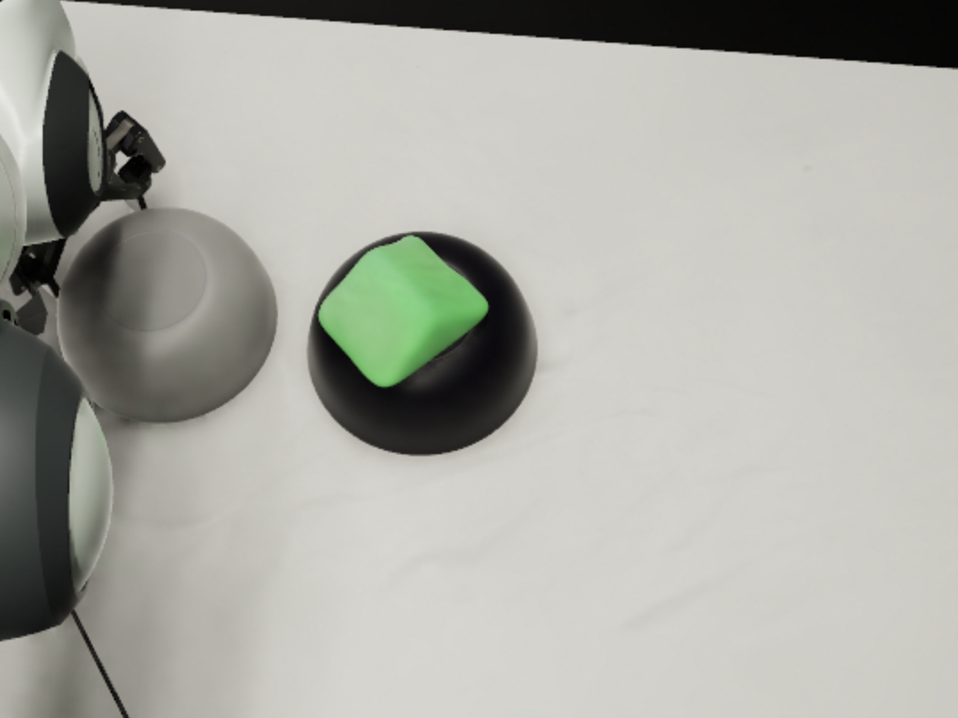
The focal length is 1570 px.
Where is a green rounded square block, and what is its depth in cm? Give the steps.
Pixel: (401, 289)
Edge pixels: (350, 358), (446, 263)
Span in pixels = √((446 − 350)² + (358 − 263)²) = 135 px
Physical span ≈ 9.5 cm
Depth = focal length × physical span ÷ span in pixels = 1570 × 9.5 ÷ 135 = 110.5 cm
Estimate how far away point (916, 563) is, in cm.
105.2
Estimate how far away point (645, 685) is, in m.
1.037
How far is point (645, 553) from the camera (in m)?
1.075
